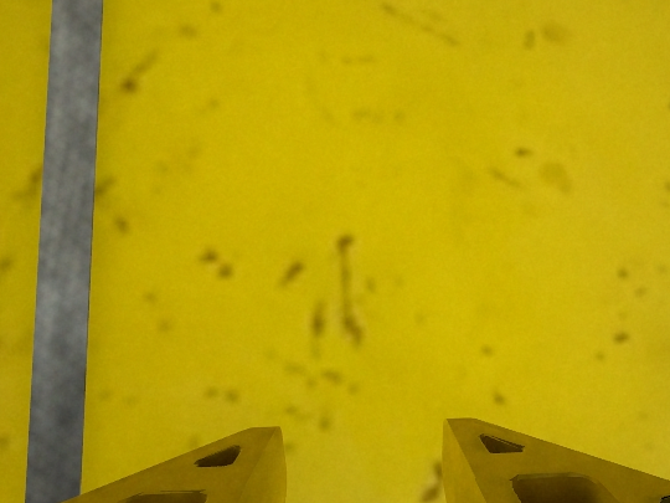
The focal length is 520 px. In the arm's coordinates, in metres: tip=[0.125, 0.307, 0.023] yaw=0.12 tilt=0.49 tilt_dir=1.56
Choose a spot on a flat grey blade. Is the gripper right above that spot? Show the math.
Flat grey blade: at (71, 311)
Where the gripper would land: (354, 386)
Error right in the image ≈ -0.071 m
Error up in the image ≈ 0.023 m
Image right, in the arm's axes = (cos(yaw), sin(yaw)) = (cos(0.12), sin(0.12)) = (0.993, 0.120)
Image up, in the arm's axes = (-sin(yaw), cos(yaw)) = (-0.120, 0.993)
Move = error right * image right + error up * image up = -0.071 * (0.993, 0.120) + 0.023 * (-0.120, 0.993) = (-0.073, 0.014) m
Target = tip + move = (0.125, 0.307) + (-0.073, 0.014) = (0.052, 0.321) m
Length of the move = sqrt((-0.073)^2 + 0.014^2) = 0.074 m
Lined up (within 0.02 m)? 0.074 >= 0.02, so no
